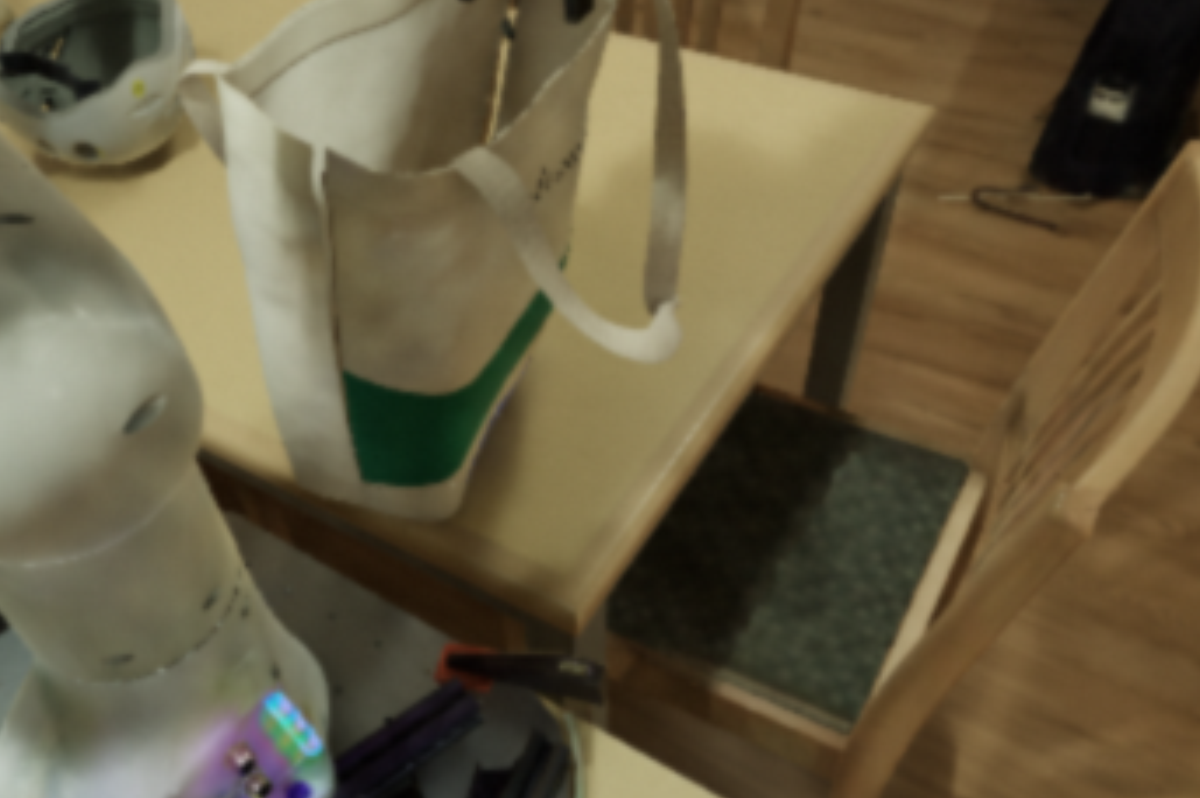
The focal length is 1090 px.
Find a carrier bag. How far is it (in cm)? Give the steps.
Position in the image: (372, 103)
Opposite edges: (248, 285), (685, 157)
Size in pixels = sqrt((685 - 248)^2 + (285 - 157)^2) = 455 px
True size: about 31.6 cm
Depth = focal length * true size / size in pixels = 1090 * 31.6 / 455 = 75.7 cm
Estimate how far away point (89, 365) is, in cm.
31.9
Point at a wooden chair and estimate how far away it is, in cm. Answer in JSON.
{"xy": [771, 533], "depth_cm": 123.2}
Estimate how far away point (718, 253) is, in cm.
104.9
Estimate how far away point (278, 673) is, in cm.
58.2
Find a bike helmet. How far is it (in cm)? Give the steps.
Position in the image: (134, 36)
Opposite edges: (3, 124), (188, 31)
Size in pixels = sqrt((188 - 3)^2 + (124 - 31)^2) = 207 px
True size: about 22.3 cm
Depth = focal length * true size / size in pixels = 1090 * 22.3 / 207 = 117.4 cm
